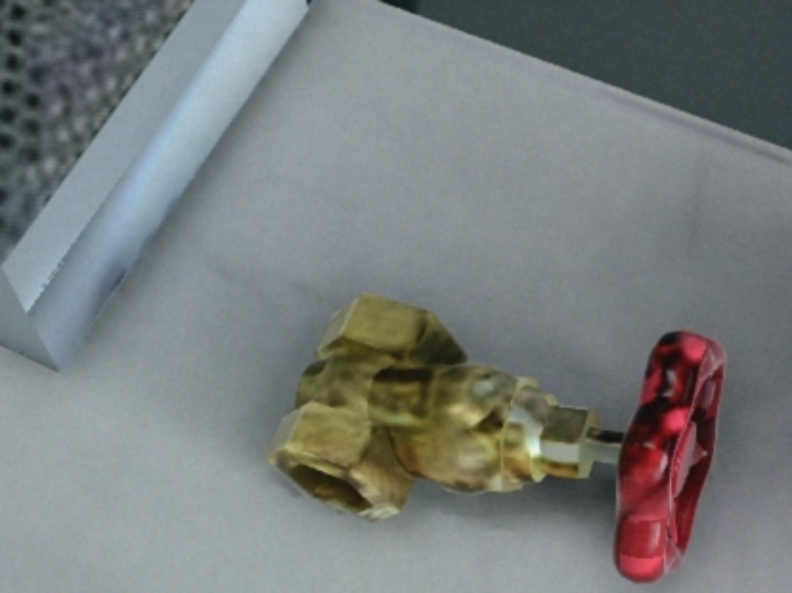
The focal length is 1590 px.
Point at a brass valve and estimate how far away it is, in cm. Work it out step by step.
Pixel: (435, 414)
Edges: (304, 372), (709, 468)
Apparent size = √((709 - 304)² + (468 - 372)²) = 416 px
Physical size ≈ 7.6 cm
Distance = focal length · physical size / apparent size = 1590 · 7.6 / 416 = 29.0 cm
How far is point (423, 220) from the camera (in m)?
0.330
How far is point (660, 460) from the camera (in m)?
0.253
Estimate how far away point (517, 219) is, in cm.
32.8
